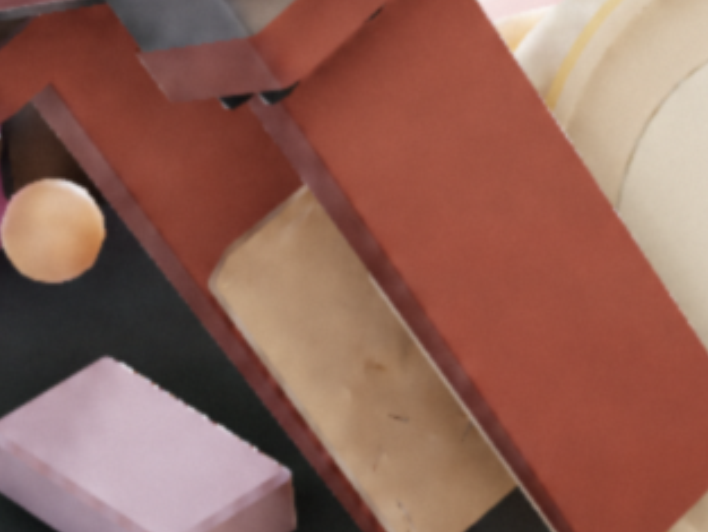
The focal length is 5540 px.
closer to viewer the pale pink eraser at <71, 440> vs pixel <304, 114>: pixel <304, 114>
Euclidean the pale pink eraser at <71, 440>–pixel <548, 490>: 85 mm
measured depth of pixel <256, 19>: 507 mm
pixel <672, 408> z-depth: 553 mm
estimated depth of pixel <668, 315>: 552 mm
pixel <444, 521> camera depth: 583 mm
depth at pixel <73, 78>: 567 mm
